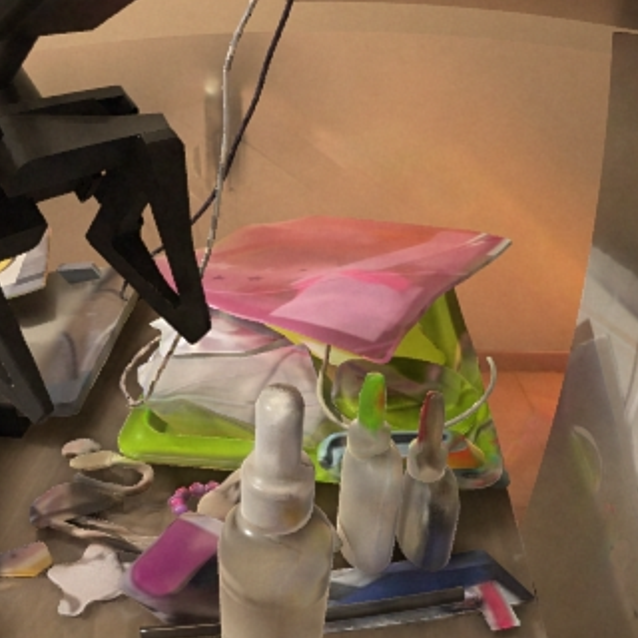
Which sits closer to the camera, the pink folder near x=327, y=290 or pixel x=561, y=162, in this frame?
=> the pink folder near x=327, y=290
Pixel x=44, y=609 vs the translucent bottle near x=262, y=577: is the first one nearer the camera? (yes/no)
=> no
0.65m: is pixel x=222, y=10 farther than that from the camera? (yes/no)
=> yes
